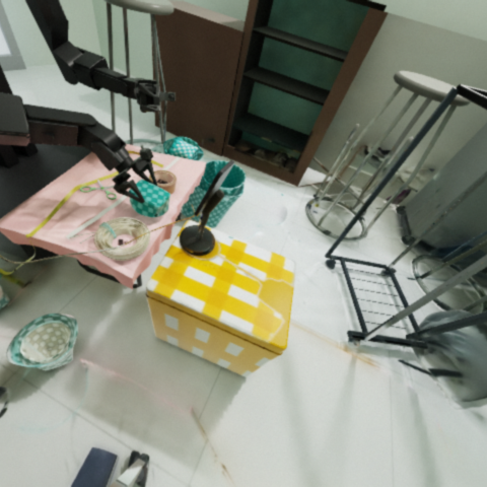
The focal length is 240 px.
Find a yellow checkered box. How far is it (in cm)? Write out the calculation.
Location: (211, 296)
Edges: (156, 267), (289, 327)
Size in pixels = √((289 − 156)² + (327 − 267)²) = 146 px
Real size ≈ 37.4 cm
Depth = focal length × real size / size in pixels = 240 × 37.4 / 146 = 61.5 cm
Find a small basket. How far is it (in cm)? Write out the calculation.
Location: (11, 351)
Edges: (16, 335), (73, 345)
Size in pixels = √((73 − 16)² + (345 − 335)²) = 58 px
Real size ≈ 16.2 cm
Depth = focal length × real size / size in pixels = 240 × 16.2 / 58 = 67.0 cm
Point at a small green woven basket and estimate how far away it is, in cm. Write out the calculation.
Location: (152, 198)
Edges: (144, 215), (157, 185)
Size in pixels = √((157 − 144)² + (215 − 185)²) = 33 px
Real size ≈ 10.8 cm
Depth = focal length × real size / size in pixels = 240 × 10.8 / 33 = 78.5 cm
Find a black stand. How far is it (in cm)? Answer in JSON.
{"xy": [193, 241], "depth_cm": 69.9}
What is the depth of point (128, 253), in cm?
66.2
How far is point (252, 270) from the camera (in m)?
0.693
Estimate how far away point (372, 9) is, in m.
1.009
